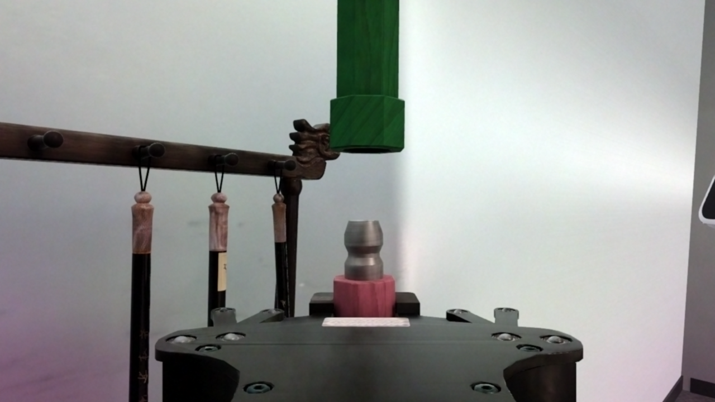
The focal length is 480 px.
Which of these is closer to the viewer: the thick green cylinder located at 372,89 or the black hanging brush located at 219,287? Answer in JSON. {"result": "thick green cylinder"}
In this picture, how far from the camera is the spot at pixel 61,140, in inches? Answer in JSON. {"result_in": 7.1}
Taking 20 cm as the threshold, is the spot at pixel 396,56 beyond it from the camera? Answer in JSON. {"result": false}
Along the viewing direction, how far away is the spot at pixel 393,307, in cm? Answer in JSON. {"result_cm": 15.4}
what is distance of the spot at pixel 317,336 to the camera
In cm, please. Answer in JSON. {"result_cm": 10.4}
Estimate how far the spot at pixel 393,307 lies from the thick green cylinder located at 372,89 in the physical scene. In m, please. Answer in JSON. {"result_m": 0.070}
